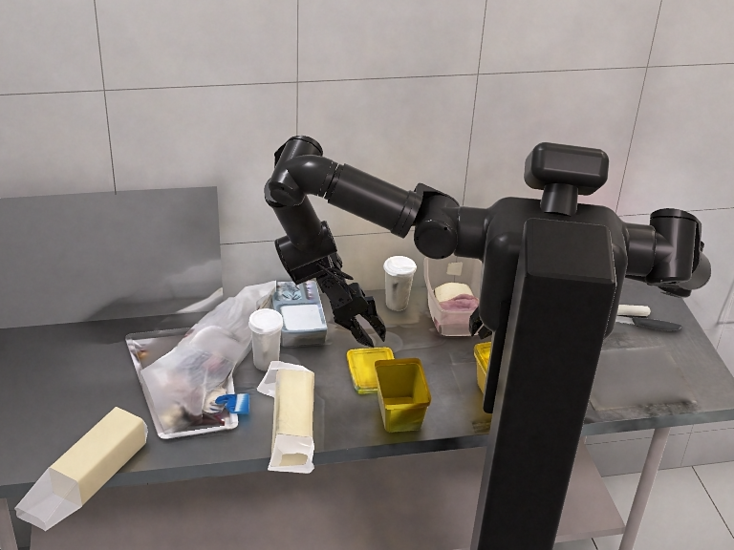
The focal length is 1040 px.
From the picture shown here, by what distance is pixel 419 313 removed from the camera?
2780 mm

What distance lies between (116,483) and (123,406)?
214 mm

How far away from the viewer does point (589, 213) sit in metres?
1.983

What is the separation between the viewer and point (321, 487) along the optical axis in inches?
121.04

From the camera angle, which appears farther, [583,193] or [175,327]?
[175,327]

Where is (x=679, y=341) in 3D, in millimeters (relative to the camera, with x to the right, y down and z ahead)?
(822, 175, 2740)

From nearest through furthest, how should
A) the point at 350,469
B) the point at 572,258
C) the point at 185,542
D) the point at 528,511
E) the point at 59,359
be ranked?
1. the point at 572,258
2. the point at 528,511
3. the point at 59,359
4. the point at 185,542
5. the point at 350,469

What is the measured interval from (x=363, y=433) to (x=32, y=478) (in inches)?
29.10

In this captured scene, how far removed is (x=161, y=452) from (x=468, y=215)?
89.8 cm

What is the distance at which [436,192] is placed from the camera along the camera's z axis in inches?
81.81

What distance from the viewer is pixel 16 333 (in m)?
2.634

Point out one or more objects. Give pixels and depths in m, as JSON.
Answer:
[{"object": "yellow tub", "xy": [401, 395], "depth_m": 2.514}]

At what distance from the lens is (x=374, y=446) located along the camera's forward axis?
7.812 ft

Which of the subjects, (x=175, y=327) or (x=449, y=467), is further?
(x=449, y=467)

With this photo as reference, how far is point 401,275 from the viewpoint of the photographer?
8.843ft

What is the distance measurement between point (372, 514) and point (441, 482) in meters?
0.244

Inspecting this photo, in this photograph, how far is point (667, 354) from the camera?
8.838 feet

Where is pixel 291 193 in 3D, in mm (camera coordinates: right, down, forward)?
(-147, -158, 2008)
